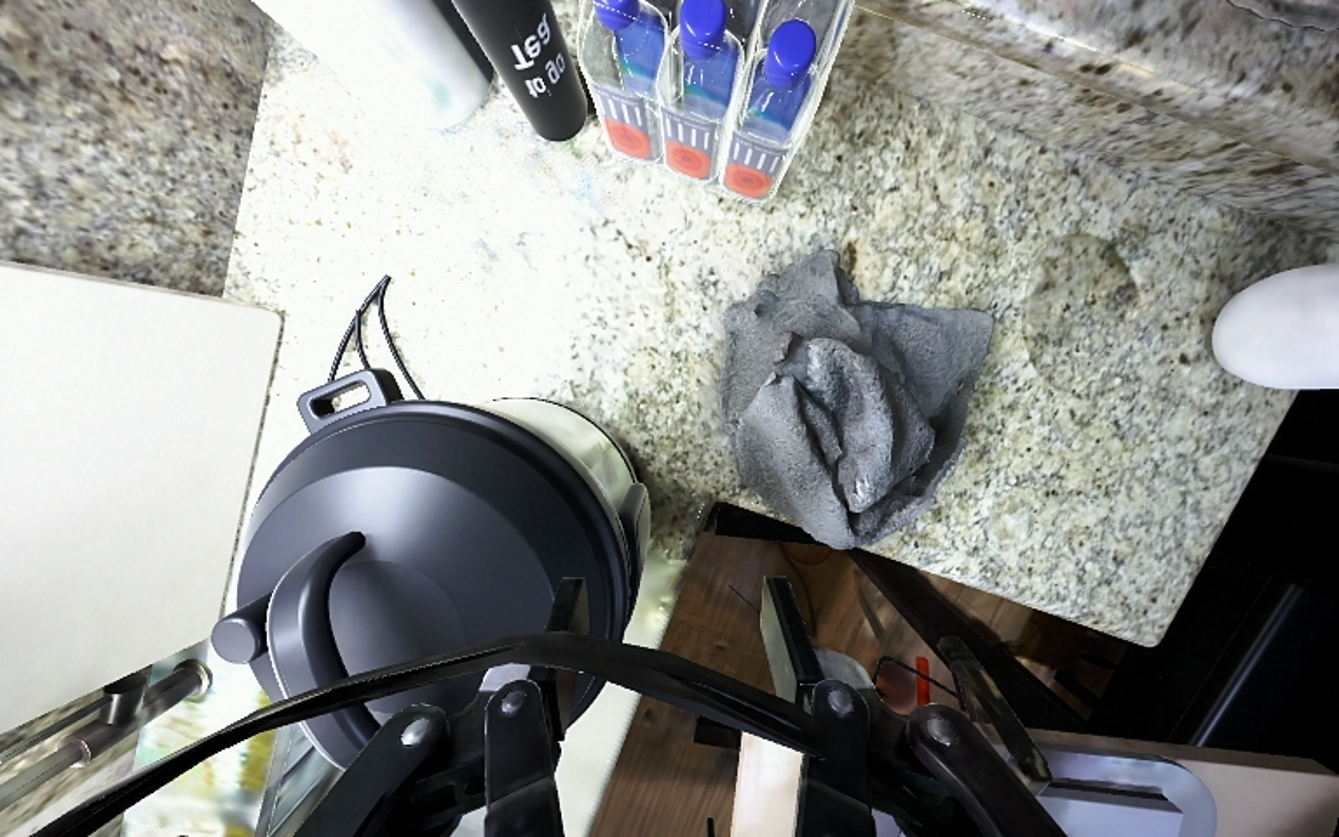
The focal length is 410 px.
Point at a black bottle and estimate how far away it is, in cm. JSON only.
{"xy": [513, 27], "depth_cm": 29.6}
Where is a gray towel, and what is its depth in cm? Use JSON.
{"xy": [867, 457], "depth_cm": 37.0}
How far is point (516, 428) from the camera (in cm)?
27.7
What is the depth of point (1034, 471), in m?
0.470
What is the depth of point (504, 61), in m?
0.327
